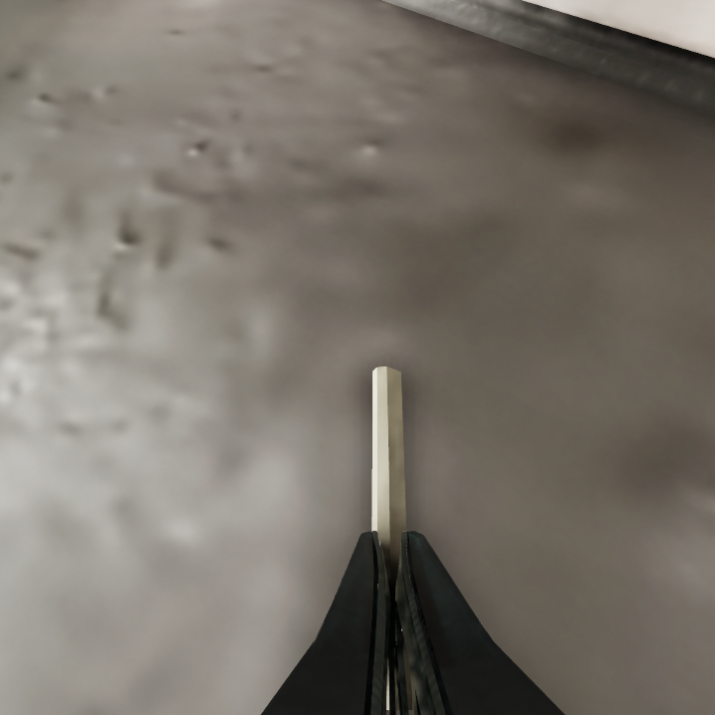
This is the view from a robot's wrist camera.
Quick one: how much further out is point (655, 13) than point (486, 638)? 12 cm
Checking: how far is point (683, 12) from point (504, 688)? 23 cm
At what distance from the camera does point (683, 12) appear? 17 cm
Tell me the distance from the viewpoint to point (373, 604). 7 cm
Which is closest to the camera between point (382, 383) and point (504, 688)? Point (504, 688)
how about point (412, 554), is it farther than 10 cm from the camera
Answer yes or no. No
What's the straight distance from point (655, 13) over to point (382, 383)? 19 cm
